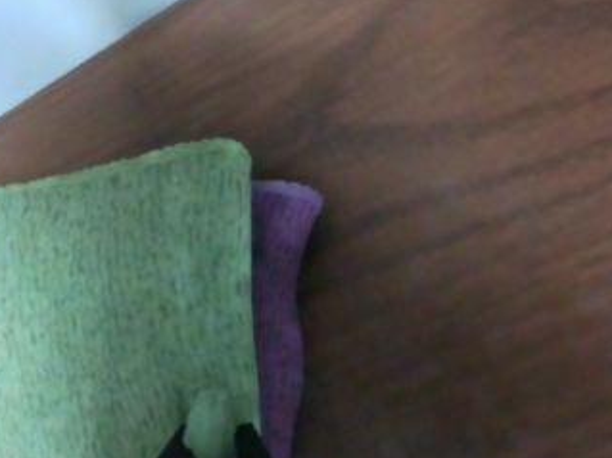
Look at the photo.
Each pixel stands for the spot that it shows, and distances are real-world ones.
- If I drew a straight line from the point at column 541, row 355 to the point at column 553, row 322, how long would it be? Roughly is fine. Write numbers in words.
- One centimetre
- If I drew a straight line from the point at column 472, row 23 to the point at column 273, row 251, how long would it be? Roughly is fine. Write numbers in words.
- Eleven centimetres
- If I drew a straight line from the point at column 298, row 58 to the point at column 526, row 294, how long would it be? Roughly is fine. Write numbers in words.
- Eleven centimetres
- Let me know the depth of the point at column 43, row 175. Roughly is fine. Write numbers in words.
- Fifteen centimetres
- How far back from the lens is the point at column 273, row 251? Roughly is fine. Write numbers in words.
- Eleven centimetres
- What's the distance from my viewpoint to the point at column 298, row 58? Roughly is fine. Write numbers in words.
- Fifteen centimetres
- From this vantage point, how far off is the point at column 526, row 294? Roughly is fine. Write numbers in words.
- Twelve centimetres
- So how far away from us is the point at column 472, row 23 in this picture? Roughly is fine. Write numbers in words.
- Fifteen centimetres
